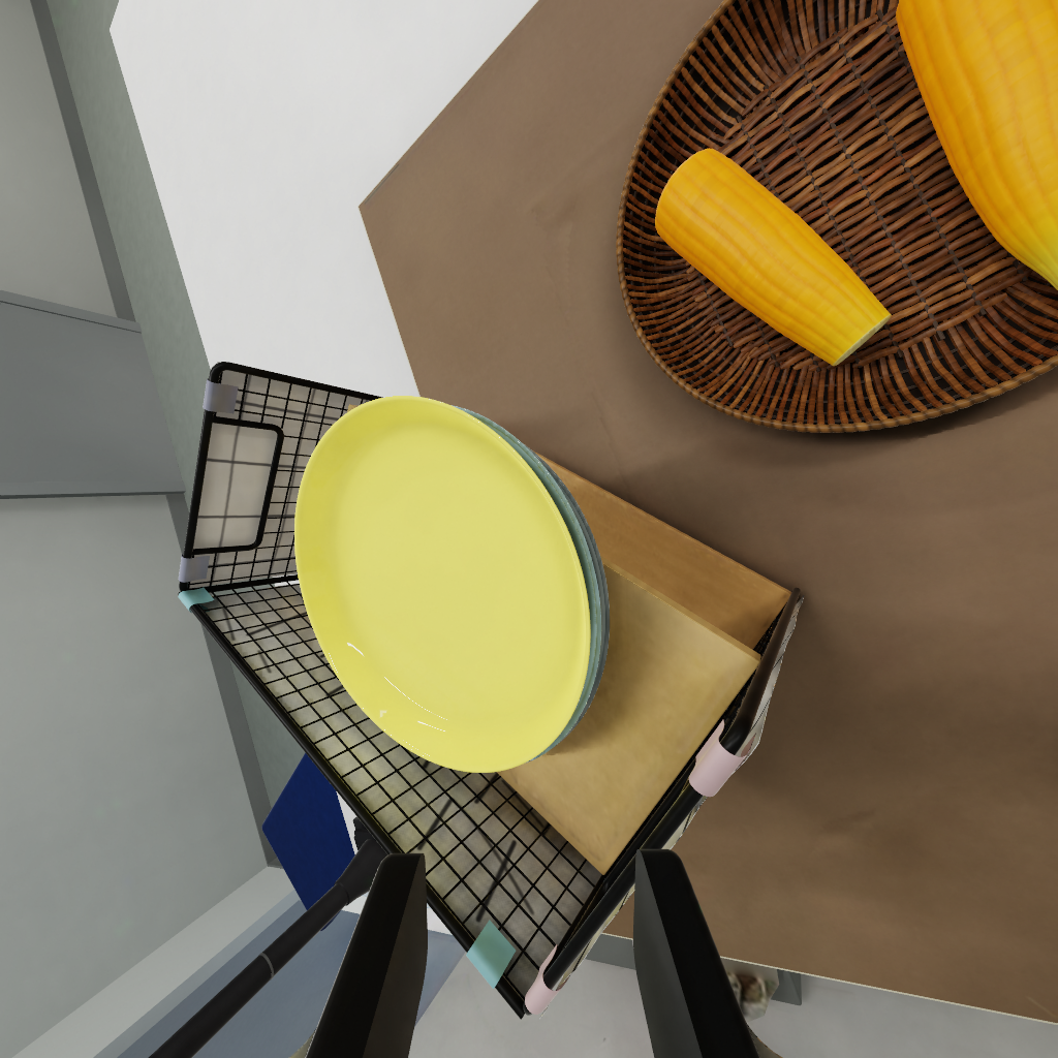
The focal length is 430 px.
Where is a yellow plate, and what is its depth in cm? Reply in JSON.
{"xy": [395, 526], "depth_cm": 23.2}
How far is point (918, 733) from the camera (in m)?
0.277
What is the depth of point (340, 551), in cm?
25.9
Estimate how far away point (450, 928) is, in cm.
18.1
